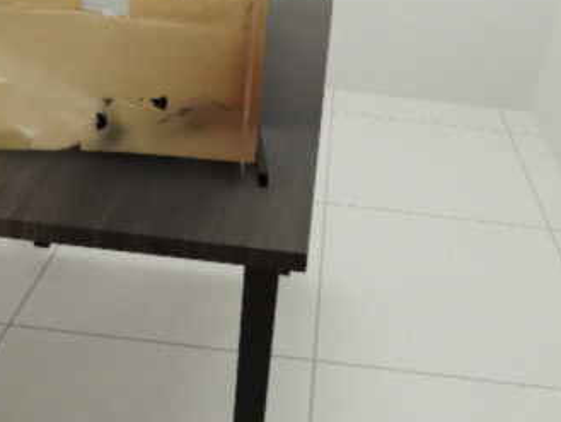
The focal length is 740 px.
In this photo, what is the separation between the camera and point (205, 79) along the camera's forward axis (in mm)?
908

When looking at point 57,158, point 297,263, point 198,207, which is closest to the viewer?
point 297,263

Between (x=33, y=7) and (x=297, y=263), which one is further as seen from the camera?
(x=33, y=7)

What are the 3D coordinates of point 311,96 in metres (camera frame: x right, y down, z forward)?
(0.048, -0.181, 1.162)

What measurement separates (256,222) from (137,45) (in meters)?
0.263

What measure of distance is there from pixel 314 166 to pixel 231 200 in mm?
144

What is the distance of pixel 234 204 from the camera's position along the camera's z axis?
34.21 inches

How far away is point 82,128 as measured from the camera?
0.938m

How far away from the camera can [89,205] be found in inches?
33.09

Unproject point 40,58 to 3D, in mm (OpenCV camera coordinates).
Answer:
(-290, -183, 896)

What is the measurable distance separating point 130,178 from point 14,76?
0.188 metres

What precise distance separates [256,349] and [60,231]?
0.901 feet

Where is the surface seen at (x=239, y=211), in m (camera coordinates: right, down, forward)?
(-0.048, 0.000, 0.857)

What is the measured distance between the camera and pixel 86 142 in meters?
0.946

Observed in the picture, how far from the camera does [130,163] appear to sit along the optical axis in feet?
3.056

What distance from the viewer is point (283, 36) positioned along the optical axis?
1398mm

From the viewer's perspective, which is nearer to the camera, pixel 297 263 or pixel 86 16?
pixel 297 263

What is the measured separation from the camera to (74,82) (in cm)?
91.2

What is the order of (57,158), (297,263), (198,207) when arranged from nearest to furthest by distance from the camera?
(297,263)
(198,207)
(57,158)

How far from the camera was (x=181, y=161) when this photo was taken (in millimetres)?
946

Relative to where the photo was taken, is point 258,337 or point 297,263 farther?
point 258,337

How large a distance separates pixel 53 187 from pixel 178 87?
190 mm

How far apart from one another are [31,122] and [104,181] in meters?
0.132
